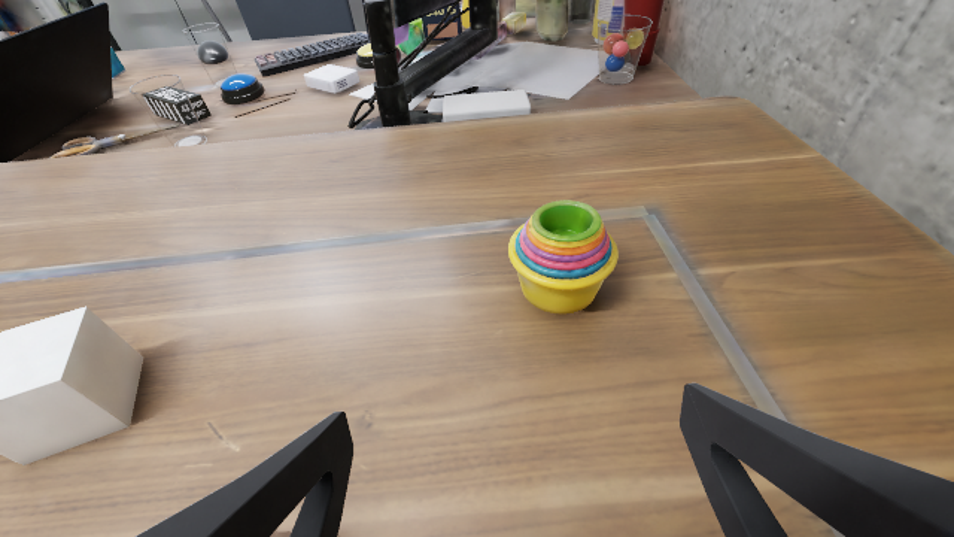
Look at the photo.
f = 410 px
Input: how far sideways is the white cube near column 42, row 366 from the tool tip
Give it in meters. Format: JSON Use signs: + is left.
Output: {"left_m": 0.285}
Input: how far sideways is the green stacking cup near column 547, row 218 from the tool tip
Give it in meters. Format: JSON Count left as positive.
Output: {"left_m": -0.046}
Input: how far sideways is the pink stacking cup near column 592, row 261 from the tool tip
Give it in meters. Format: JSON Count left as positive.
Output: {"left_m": -0.075}
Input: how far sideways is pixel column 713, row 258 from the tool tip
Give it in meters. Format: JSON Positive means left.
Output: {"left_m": -0.206}
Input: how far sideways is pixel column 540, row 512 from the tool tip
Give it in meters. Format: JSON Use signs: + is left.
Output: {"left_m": -0.027}
